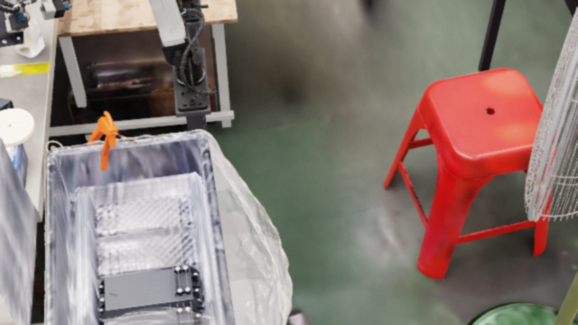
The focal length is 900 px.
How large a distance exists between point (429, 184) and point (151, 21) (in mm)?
983

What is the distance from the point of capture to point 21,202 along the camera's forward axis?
173.8 cm

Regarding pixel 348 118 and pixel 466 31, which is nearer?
pixel 348 118

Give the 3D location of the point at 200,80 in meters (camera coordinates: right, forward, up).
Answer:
(-0.205, 2.097, 0.191)

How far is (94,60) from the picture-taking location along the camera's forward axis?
2.878 m

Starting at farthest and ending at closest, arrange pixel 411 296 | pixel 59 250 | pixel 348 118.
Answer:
pixel 348 118
pixel 411 296
pixel 59 250

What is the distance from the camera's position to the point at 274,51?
315.1 centimetres

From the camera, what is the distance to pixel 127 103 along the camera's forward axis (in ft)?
9.157

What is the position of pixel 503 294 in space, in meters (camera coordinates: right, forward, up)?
(0.609, 2.552, -0.375)

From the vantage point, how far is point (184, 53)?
196.4 cm

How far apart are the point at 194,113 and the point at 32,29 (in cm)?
44.3

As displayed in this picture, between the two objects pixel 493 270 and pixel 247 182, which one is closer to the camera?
pixel 493 270

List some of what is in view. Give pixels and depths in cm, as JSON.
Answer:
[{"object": "red plastic stool", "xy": [453, 112], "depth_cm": 235.6}, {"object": "clear plastic liner film", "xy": [260, 268], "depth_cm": 180.8}]

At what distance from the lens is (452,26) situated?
322.9 cm

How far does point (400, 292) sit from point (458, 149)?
503 mm

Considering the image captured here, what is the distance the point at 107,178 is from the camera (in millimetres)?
2056

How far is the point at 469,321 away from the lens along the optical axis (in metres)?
2.499

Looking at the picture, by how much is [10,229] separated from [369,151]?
4.822 feet
